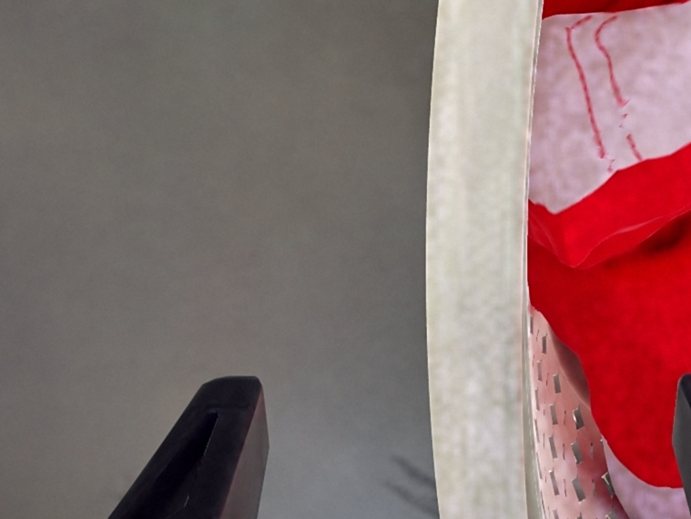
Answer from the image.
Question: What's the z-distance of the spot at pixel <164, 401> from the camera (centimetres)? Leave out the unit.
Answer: 29.0

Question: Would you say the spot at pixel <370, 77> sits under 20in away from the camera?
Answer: Yes.

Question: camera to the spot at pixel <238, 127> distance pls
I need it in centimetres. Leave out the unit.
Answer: 27.0

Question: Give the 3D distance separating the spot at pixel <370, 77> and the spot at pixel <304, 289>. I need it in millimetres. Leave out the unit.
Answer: 59

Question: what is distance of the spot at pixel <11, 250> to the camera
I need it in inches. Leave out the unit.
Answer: 11.1

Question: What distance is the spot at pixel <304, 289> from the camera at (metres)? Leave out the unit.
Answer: 0.279

